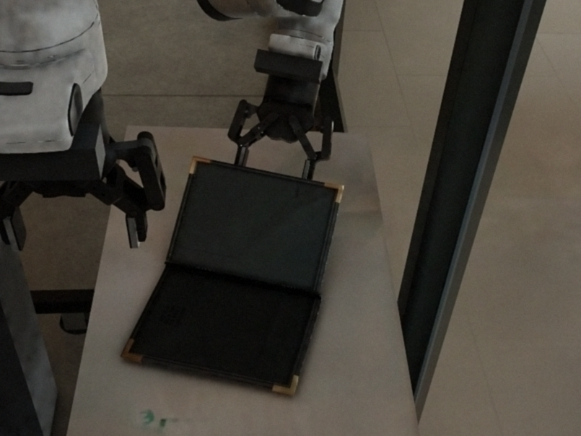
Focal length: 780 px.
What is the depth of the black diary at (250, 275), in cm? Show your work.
True size ≈ 21.4 cm
Endpoints: (166, 257), (320, 291)
Size in the image = √((320 − 166)² + (291 − 257)²) = 158 px
Distance = focal length × true size ÷ size in the image = 780 × 21.4 ÷ 158 = 105.6 cm
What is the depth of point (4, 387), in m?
1.475
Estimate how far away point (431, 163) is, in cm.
110.1
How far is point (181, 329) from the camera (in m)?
0.973
